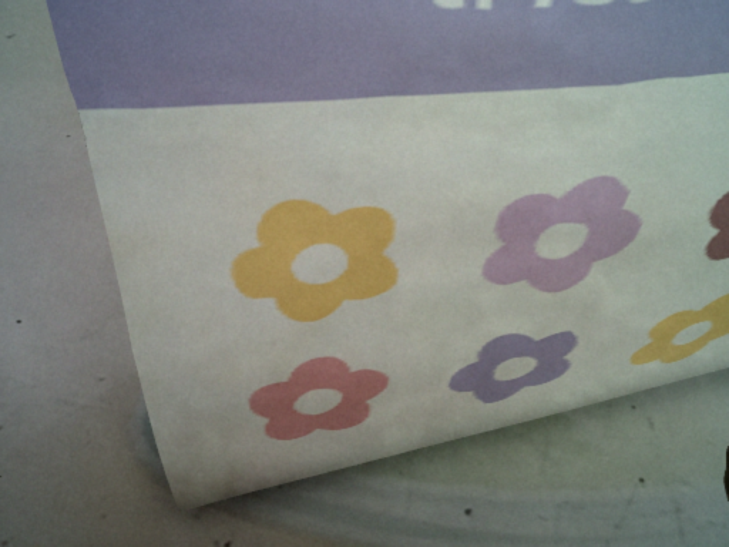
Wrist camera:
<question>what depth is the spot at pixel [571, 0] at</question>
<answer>about 115 mm</answer>
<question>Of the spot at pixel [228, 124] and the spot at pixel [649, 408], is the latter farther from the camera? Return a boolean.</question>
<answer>true</answer>
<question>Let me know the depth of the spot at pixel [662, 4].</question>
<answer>about 118 mm</answer>
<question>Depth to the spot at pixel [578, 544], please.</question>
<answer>about 193 mm</answer>
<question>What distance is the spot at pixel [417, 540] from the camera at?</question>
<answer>about 193 mm</answer>
